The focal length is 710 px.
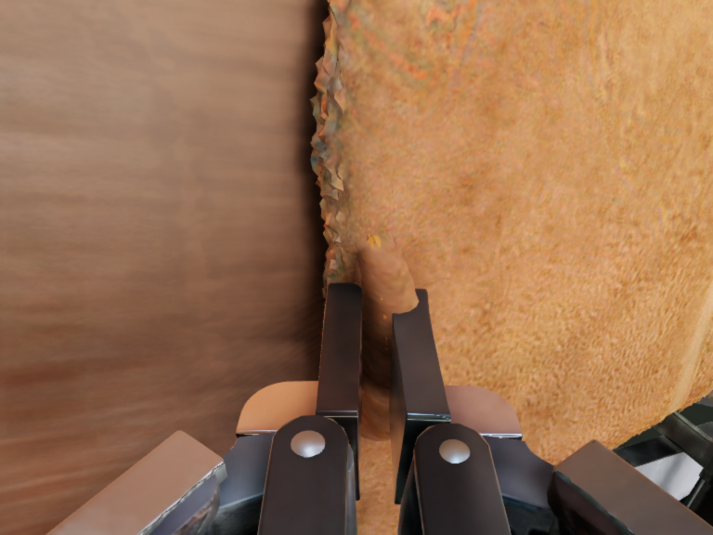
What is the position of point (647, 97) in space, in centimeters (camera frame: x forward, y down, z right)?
(15.9, -3.8, 6.5)

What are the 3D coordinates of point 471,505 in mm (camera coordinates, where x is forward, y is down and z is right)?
(90, 30, 15)

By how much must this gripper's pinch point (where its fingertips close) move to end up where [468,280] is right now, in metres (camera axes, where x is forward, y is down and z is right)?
(0.011, -0.010, 0.021)

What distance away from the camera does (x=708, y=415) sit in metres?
1.47

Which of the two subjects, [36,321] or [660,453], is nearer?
[36,321]

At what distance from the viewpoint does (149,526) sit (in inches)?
3.53

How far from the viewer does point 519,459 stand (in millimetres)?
103

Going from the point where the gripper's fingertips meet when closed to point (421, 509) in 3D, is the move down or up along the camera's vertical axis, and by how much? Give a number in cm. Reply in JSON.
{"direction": "down", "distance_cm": 1.8}

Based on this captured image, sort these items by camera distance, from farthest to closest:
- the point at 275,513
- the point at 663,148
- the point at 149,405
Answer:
the point at 663,148, the point at 149,405, the point at 275,513

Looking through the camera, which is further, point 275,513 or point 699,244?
point 699,244

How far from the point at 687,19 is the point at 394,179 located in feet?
0.26

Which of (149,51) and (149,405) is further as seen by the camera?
(149,405)

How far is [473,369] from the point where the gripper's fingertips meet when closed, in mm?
42

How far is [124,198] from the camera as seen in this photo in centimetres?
11.4

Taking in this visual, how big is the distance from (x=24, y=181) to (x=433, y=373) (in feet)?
0.23

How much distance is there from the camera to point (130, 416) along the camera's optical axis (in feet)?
0.45

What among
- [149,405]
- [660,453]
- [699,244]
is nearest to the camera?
[149,405]

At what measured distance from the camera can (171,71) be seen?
0.11m

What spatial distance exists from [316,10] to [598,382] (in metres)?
0.15

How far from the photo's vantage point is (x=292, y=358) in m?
0.15

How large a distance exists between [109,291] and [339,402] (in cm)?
4.4

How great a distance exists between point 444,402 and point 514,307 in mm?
67

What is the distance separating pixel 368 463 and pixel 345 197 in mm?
73

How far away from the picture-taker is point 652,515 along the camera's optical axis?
91 millimetres

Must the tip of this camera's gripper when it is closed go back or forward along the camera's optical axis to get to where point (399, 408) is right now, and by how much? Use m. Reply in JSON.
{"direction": "back", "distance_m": 0.029}

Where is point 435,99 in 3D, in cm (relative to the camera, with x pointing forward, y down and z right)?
(12.7, -3.0, 1.4)

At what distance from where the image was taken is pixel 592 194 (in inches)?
6.51
